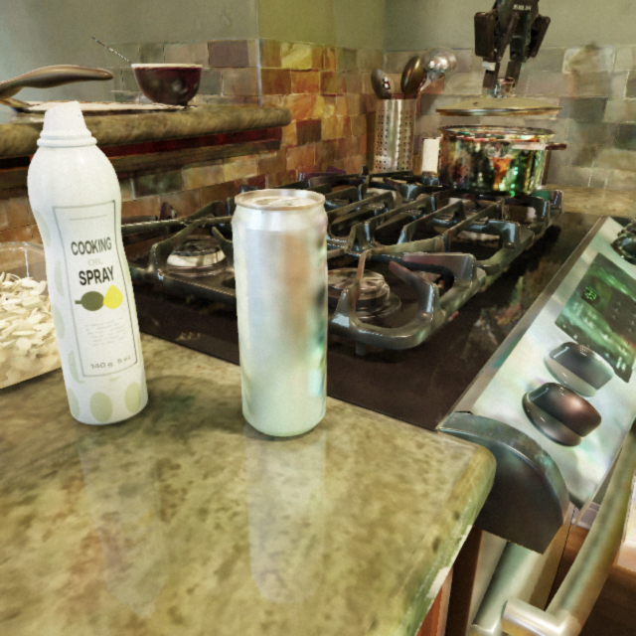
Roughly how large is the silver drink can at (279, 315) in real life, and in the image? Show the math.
Actual size: about 15.8 cm
Endpoints: (279, 188), (279, 436)
Size in pixels = 436 - 188 = 248 px
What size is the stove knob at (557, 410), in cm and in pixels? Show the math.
Actual size: about 5.0 cm
Endpoints: (535, 389), (584, 437)
Size in pixels = sqrt((584 - 535)^2 + (437 - 389)^2) = 69 px
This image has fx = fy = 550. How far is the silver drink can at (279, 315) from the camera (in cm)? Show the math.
Distance = focal length * actual size / size in pixels = 550 * 15.8 / 248 = 35.0 cm
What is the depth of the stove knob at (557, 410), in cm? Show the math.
Distance = focal length * actual size / size in pixels = 550 * 5.0 / 69 = 39.9 cm
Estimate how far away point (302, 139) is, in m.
1.17
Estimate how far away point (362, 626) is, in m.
0.24
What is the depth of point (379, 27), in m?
1.38
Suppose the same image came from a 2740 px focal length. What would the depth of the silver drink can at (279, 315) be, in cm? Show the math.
Distance = focal length * actual size / size in pixels = 2740 * 15.8 / 248 = 174.6 cm
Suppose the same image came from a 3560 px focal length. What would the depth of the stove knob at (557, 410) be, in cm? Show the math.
Distance = focal length * actual size / size in pixels = 3560 * 5.0 / 69 = 258.0 cm
